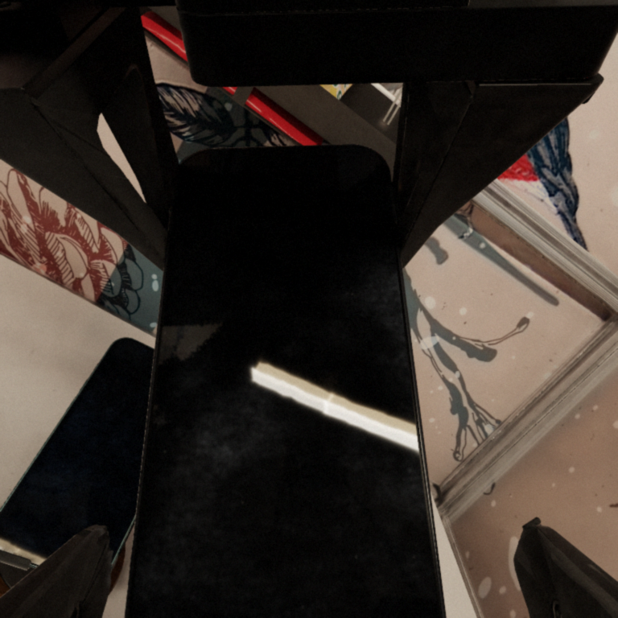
depth to pixel (311,260): 5in.
which farther the black phone at pixel (329,435) or pixel (367,5): The black phone at pixel (329,435).
measured distance pixel (181,129) to the black phone at pixel (329,435): 20in.
pixel (508,382) distance from pixel (311,260): 25in.
depth at pixel (90,324): 20in.
